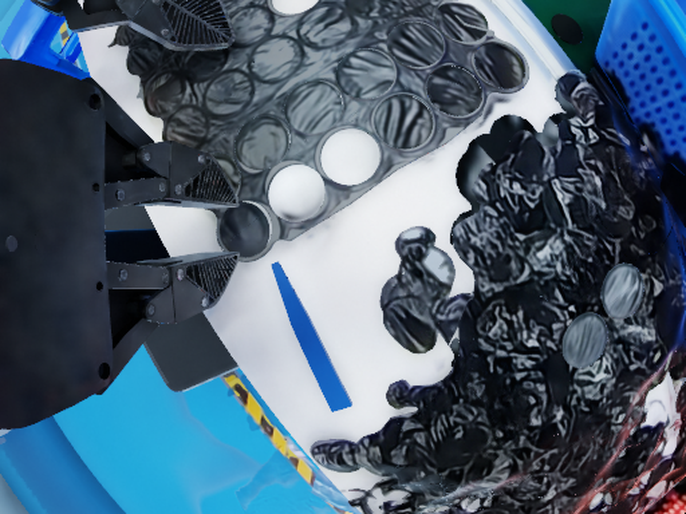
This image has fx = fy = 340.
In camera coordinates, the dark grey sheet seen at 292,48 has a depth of 20.4 cm.
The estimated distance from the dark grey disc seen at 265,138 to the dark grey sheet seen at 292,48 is 6.9 cm.
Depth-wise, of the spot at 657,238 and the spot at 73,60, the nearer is the spot at 657,238.
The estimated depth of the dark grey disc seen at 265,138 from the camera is 21.1 cm.
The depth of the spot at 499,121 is 19.5 cm.
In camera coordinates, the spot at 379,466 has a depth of 21.7 cm.
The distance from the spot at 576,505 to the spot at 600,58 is 36.8 cm.
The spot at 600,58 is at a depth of 17.2 cm.
